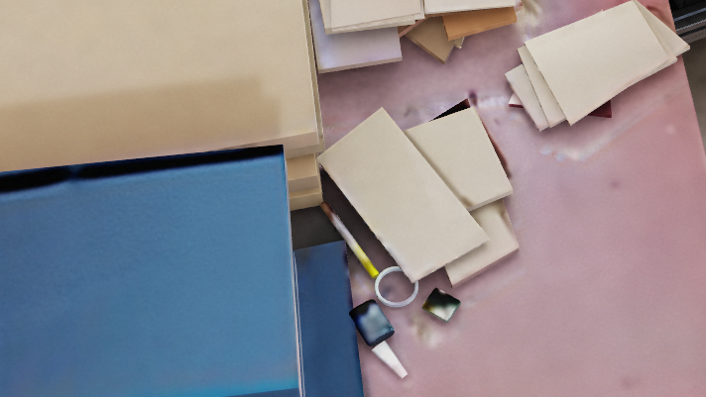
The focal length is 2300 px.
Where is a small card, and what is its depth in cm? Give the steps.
Position in the image: (406, 208)
Edges: (367, 226), (436, 173)
Apparent span = √((436 − 367)² + (226 − 173)²) = 87 px
Physical span ≈ 7.8 cm
Distance from the camera = focal length × physical span ÷ apparent span = 2300 × 7.8 ÷ 87 = 206.2 cm
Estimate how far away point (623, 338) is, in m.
1.97
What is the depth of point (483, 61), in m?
2.14
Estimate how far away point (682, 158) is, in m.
2.07
